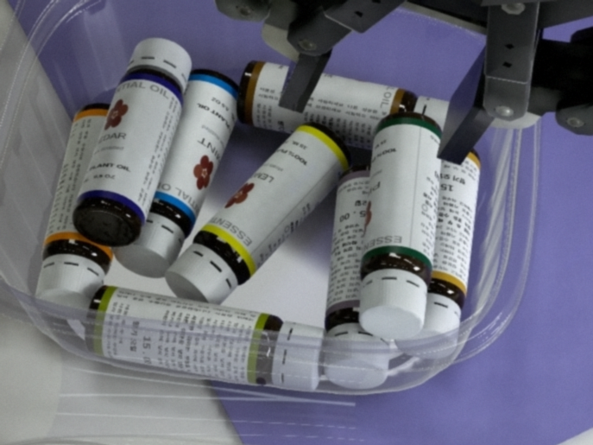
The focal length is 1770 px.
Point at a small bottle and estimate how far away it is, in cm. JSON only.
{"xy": [137, 139], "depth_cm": 60.1}
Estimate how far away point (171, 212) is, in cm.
61.0
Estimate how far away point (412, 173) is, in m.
0.593
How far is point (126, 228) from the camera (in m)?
0.592
